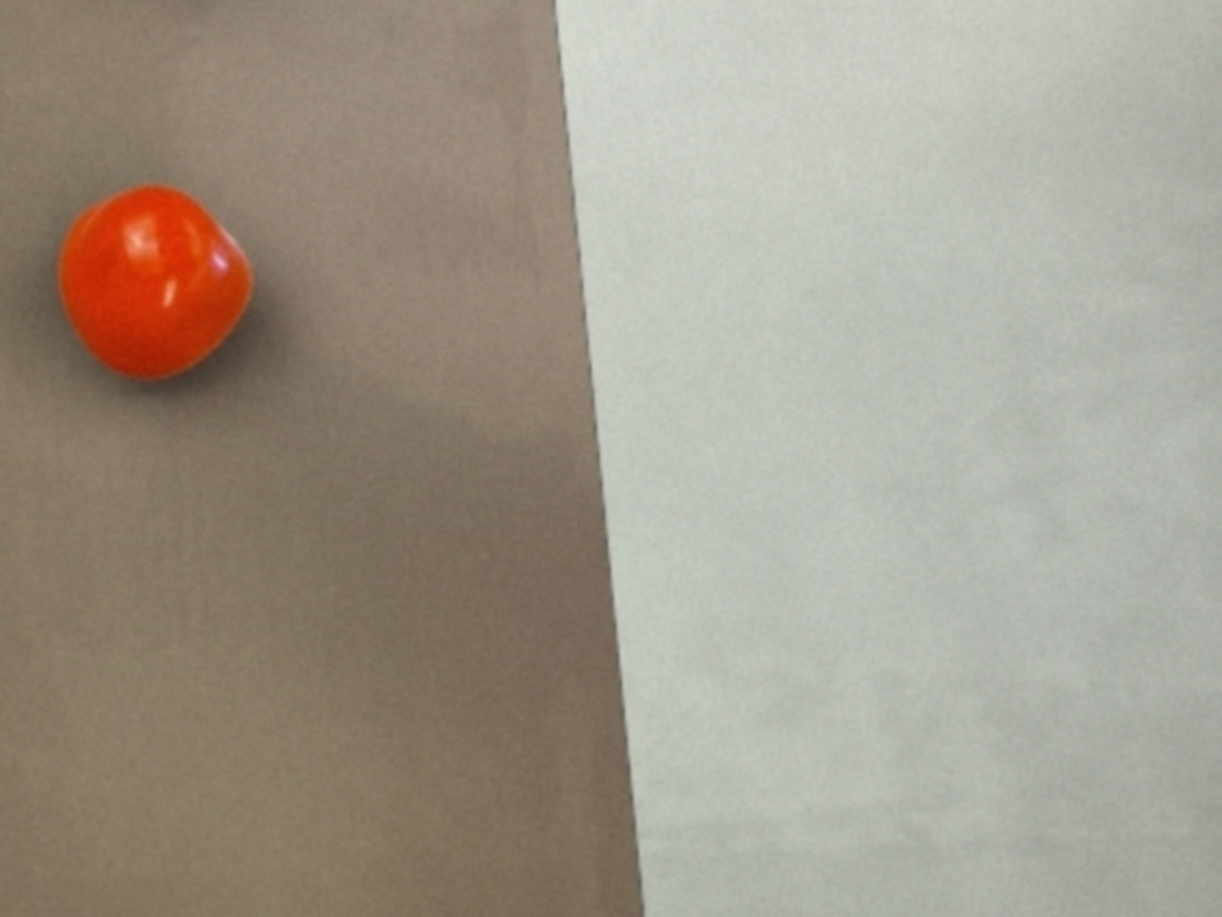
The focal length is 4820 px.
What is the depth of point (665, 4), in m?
2.202
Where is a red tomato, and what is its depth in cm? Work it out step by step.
Position in the image: (126, 298)
Opposite edges: (80, 214), (213, 347)
Apparent span = sqrt((213 - 80)**2 + (347 - 214)**2) = 188 px
True span ~ 4.6 cm
Distance = focal length * true span / apparent span = 4820 * 4.6 / 188 = 117.9 cm
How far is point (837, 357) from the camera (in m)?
2.108
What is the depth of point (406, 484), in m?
1.140
